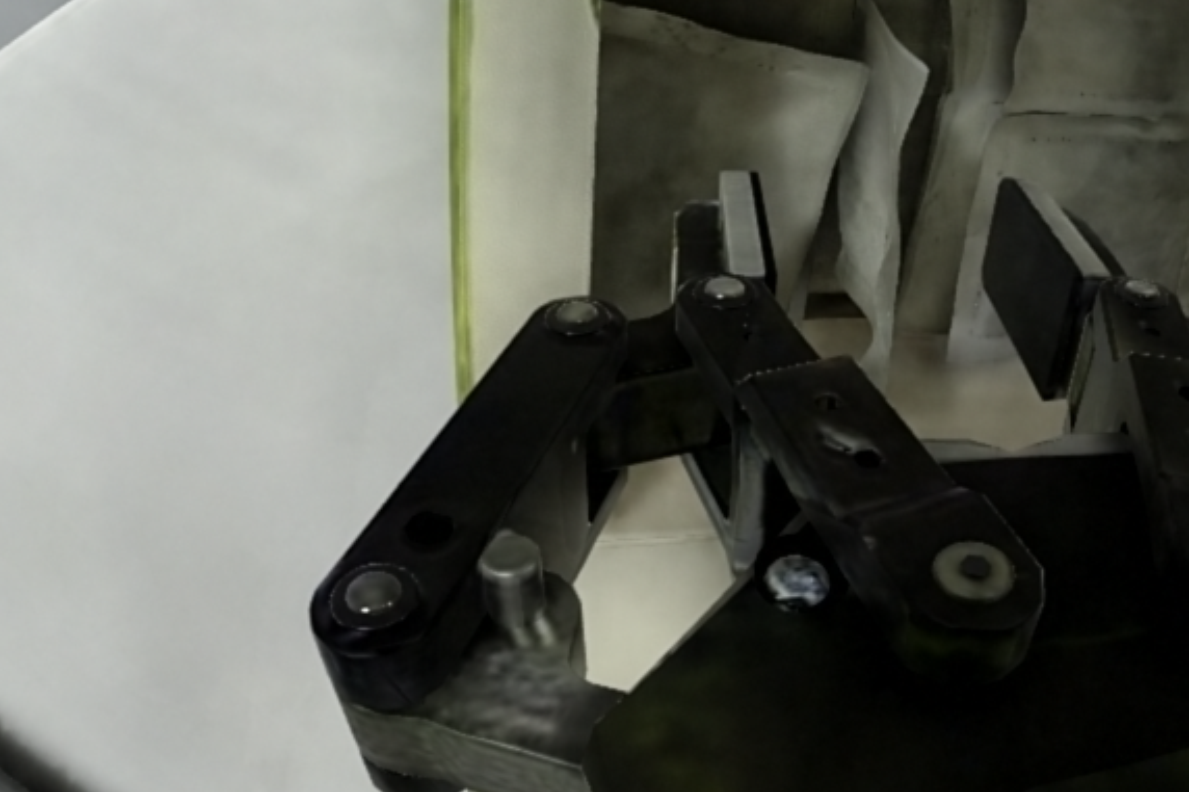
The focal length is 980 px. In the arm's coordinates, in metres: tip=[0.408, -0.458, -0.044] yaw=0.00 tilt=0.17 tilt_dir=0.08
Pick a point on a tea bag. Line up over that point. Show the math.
Tea bag: at (867, 134)
Going straight down, the gripper lands at: (819, 159)
Gap right in the image ≈ 0.008 m
Gap up in the image ≈ 0.008 m
Image right, in the arm's axes = (cos(yaw), sin(yaw)) = (cos(0.00), sin(0.00)) = (1.000, 0.000)
Image up, in the arm's axes = (-sin(yaw), cos(yaw)) = (0.000, 1.000)
Move = gap right * image right + gap up * image up = 0.008 * (1.000, 0.000) + 0.008 * (0.000, 1.000) = (0.008, 0.008) m
Goal = tip + move = (0.408, -0.458) + (0.008, 0.008) = (0.416, -0.450) m
Distance to move = sqrt(0.008^2 + 0.008^2) = 0.011 m
Lined up already (within 0.02 m)? 0.011 < 0.02, so yes
